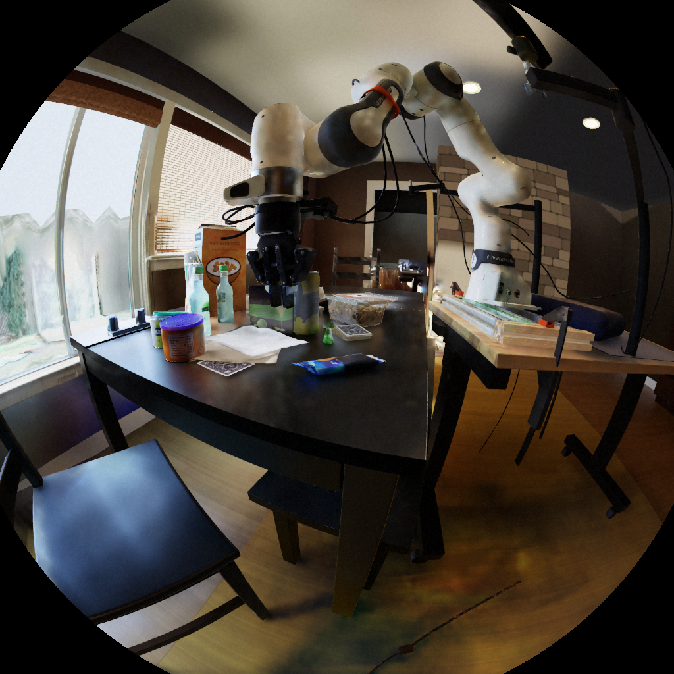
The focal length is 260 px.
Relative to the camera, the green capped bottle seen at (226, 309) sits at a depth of 0.679 metres.
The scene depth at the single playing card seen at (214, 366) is 0.390 metres.
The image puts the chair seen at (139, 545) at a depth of 0.253 metres.
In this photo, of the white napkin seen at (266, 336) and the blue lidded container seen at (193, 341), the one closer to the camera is the blue lidded container.
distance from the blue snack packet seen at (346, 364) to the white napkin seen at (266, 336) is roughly 0.223 metres
